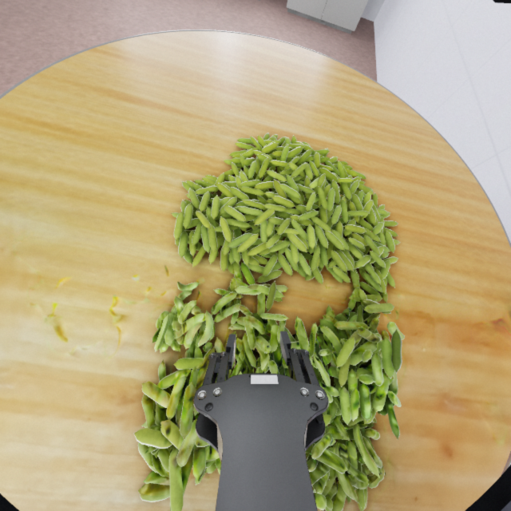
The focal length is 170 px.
Prompt: in the cam frame, jaws up or down toward the spot at <261, 223>
Response: Up.

Prompt: Check the distance from my fingertips to the spot at <418, 298>.
Response: 35.1 centimeters.

Prompt: In the eye-in-hand camera, how far vertically is the spot at <122, 304> from the gripper's approach line?
Response: Up: 0.3 centimeters.

Prompt: Tell me how much farther the gripper must advance to line up with the spot at <261, 223>.
Response: 14.1 centimeters.

